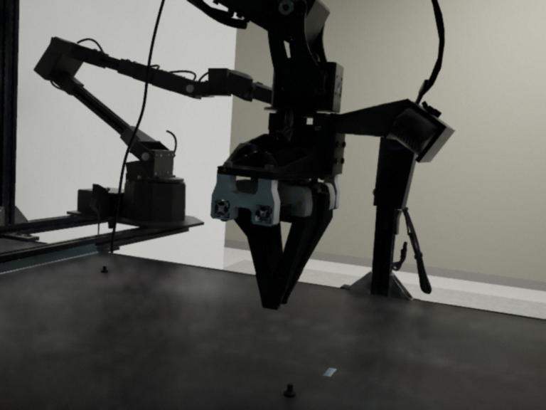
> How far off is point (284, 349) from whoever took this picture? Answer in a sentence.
Point (284, 349) lies at roughly 51.1 cm from the camera.
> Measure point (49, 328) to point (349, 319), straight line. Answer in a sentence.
Measured point to point, point (49, 328) and point (349, 319) are 28.5 cm apart.
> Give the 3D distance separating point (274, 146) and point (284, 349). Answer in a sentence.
The distance from point (274, 146) to point (284, 349) is 17.9 cm.
